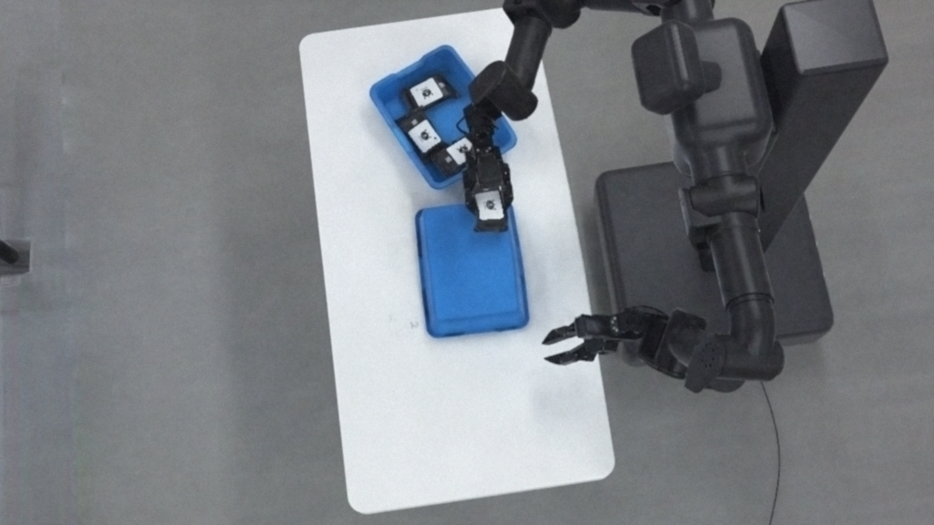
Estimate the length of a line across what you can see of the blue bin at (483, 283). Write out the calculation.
Actual span ≈ 24.2 cm
Opposite edges: (419, 274), (522, 263)
Span in pixels = √((522 - 419)² + (274 - 263)²) = 104 px
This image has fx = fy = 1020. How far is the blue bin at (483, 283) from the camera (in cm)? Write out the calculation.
Distance = focal length · actual span / span in pixels = 1020 · 24.2 / 104 = 237.3 cm
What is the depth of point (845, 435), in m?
3.02
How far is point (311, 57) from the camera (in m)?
2.58
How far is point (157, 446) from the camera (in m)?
3.05
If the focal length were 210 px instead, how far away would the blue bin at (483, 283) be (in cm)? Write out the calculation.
Distance = focal length · actual span / span in pixels = 210 · 24.2 / 104 = 48.9 cm
